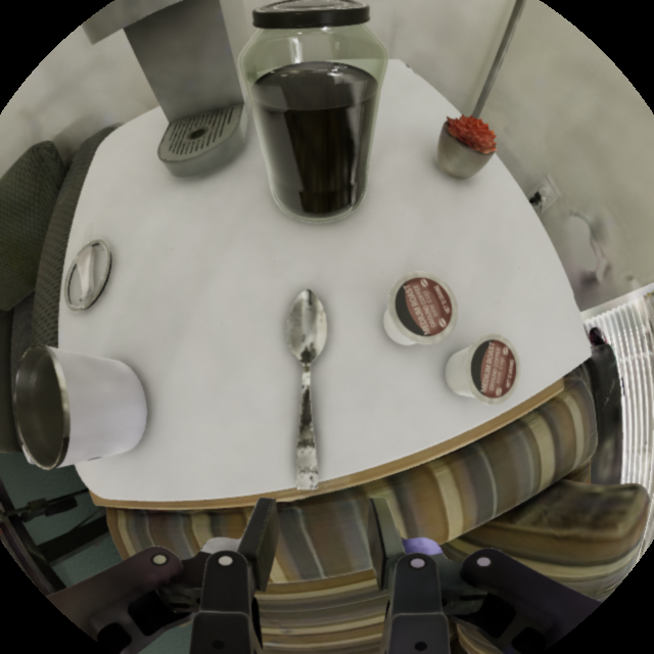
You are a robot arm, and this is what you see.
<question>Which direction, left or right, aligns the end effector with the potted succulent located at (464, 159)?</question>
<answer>right</answer>
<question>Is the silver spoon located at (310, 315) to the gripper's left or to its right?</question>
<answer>left</answer>
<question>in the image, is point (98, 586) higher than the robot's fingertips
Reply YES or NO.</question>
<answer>NO</answer>
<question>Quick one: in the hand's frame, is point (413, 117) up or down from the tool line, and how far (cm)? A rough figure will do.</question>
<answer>up by 37 cm</answer>
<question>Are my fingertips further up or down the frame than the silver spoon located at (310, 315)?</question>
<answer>down</answer>
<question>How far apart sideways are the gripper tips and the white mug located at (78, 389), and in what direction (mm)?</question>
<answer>left by 160 mm</answer>
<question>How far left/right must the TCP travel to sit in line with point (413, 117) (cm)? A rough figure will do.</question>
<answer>right by 12 cm</answer>
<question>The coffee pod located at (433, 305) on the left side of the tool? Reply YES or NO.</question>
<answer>NO</answer>
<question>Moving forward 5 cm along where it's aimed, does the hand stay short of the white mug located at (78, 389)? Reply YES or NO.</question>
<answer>NO</answer>
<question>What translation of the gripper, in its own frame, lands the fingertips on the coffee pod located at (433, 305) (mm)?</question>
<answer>right by 71 mm, then up by 97 mm, then forward by 66 mm</answer>
